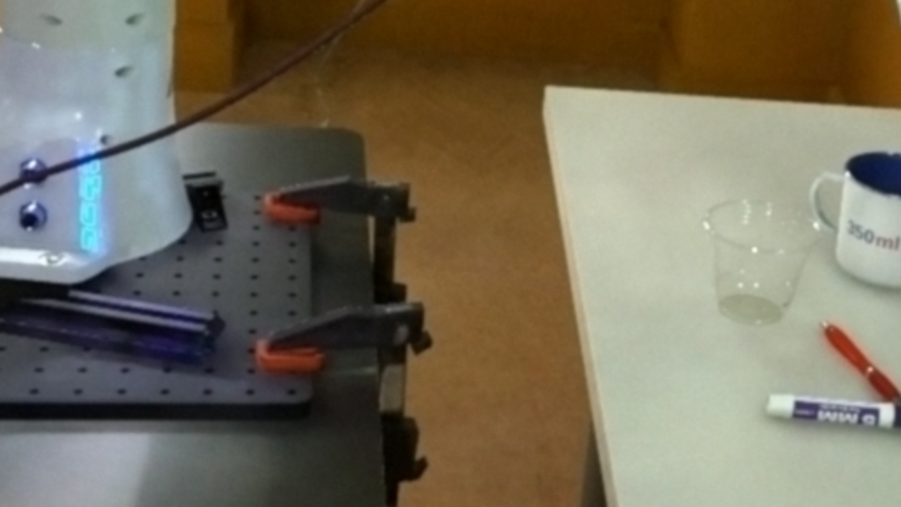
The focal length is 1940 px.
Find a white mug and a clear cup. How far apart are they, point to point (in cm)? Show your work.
White mug: pixel (880, 199), depth ≈ 161.9 cm
Clear cup: pixel (763, 264), depth ≈ 151.8 cm
Difference in the image plane ≈ 10.9 cm
Depth difference = 161.9 - 151.8 = 10.1 cm
Straight-line distance = sqrt(difference in the image plane^2 + depth difference^2) = sqrt(10.9^2 + 10.1^2) = 14.9 cm
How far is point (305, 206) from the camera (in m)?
1.44
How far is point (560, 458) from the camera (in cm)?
276.7
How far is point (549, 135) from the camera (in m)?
1.91
